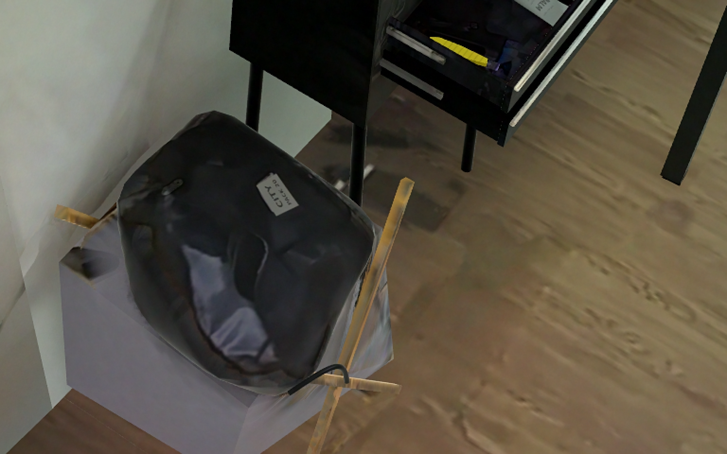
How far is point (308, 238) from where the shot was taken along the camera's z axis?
2.399 m

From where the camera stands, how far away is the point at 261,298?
2306 mm

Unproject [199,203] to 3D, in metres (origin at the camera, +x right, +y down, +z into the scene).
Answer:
(-0.235, -0.033, 2.376)

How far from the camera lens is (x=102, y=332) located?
8.234 feet

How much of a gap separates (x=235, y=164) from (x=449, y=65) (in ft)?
1.201

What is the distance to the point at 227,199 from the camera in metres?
2.384

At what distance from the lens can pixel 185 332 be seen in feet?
7.504

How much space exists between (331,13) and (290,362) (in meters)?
0.482

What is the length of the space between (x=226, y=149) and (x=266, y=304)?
0.269 m

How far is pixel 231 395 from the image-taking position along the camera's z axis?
7.719ft

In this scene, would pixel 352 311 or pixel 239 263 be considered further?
pixel 352 311

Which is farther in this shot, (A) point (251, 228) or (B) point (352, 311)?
(B) point (352, 311)

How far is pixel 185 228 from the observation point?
2.352m

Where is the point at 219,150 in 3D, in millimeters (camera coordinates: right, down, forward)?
(-212, -112, 2438)

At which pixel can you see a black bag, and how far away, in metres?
(202, 213), 2.366 metres

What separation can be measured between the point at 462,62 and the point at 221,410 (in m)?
0.616

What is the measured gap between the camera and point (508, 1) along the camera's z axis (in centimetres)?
236.9

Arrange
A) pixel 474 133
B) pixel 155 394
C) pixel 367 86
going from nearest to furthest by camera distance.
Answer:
pixel 367 86, pixel 155 394, pixel 474 133
